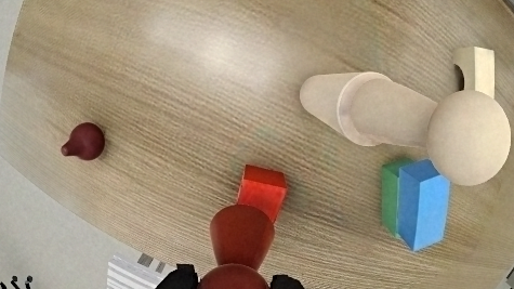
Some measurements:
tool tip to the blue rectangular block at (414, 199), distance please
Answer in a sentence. Measured at the fingertips, my distance to the blue rectangular block at (414, 199) is 0.122 metres.
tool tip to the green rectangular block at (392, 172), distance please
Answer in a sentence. Measured at the fingertips, my distance to the green rectangular block at (392, 172) is 0.140 metres.
